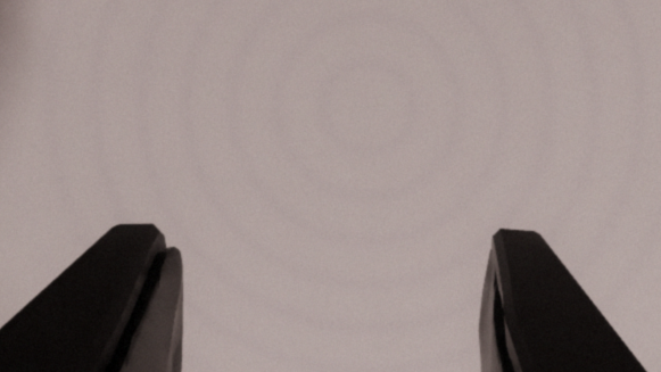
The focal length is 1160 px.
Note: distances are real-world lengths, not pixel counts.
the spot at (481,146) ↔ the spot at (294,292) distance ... 4 centimetres.
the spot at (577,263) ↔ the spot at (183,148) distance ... 6 centimetres.
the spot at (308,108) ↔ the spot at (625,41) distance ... 5 centimetres.
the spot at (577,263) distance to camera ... 18 centimetres.
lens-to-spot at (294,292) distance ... 18 centimetres.
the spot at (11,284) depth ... 18 centimetres.
